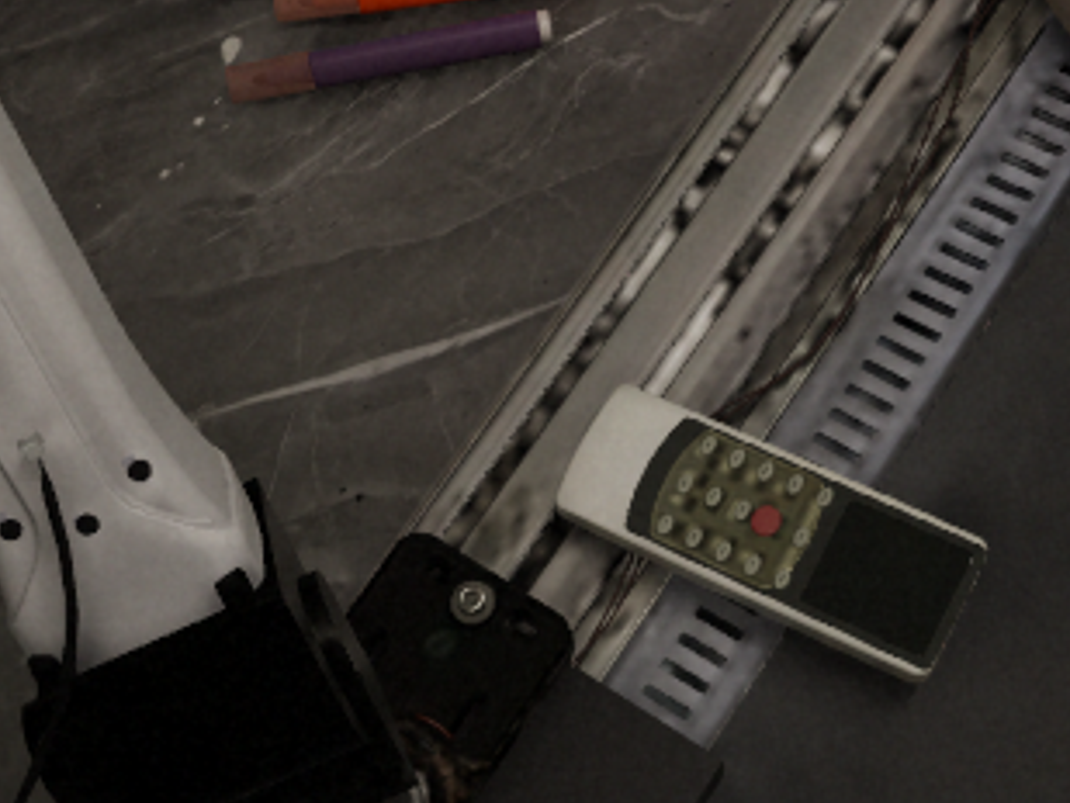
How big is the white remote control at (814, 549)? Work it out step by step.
True size ≈ 13.7 cm
Edges: (582, 443), (958, 616)
Apparent size = √((958 − 582)² + (616 − 443)²) = 414 px
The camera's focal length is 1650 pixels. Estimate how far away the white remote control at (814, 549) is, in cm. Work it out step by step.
Distance from the camera = focal length × true size ÷ apparent size = 1650 × 13.7 ÷ 414 = 54.6 cm
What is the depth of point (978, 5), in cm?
62.4
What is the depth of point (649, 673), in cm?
56.6
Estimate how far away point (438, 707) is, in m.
0.55
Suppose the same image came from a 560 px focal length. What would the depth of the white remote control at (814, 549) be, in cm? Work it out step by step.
Distance from the camera = focal length × true size ÷ apparent size = 560 × 13.7 ÷ 414 = 18.5 cm
